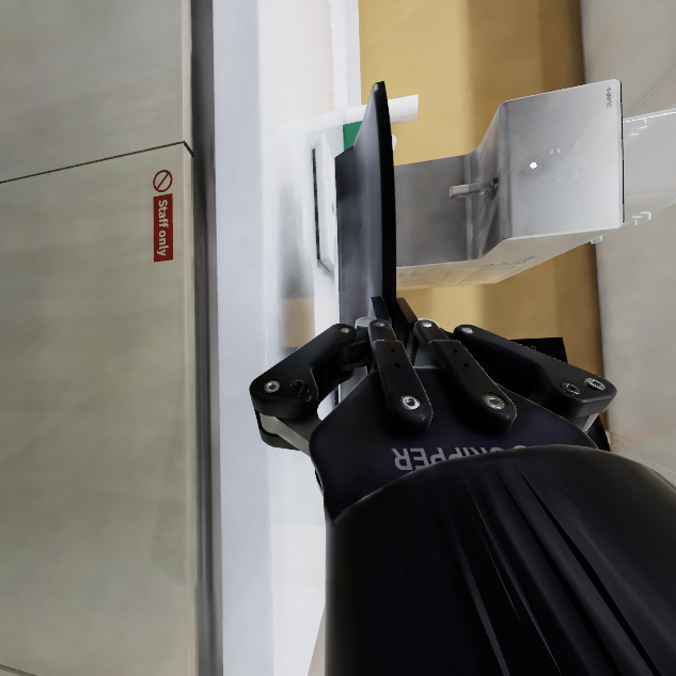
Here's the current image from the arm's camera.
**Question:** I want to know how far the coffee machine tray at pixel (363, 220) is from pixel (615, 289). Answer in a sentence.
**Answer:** The 3D distance between the coffee machine tray at pixel (363, 220) and pixel (615, 289) comes to 83.1 cm.

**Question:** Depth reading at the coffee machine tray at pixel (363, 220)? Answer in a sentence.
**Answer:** The distance between the lens and the coffee machine tray at pixel (363, 220) is 19.5 cm.

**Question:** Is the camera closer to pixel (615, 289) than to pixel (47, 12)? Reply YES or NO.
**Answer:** NO

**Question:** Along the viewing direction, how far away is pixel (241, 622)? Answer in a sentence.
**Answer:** By my estimate, pixel (241, 622) is 20.2 cm from the camera.

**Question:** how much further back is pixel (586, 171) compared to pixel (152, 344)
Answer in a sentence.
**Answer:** Pixel (586, 171) sits deeper in the scene than pixel (152, 344), by 5.9 cm.

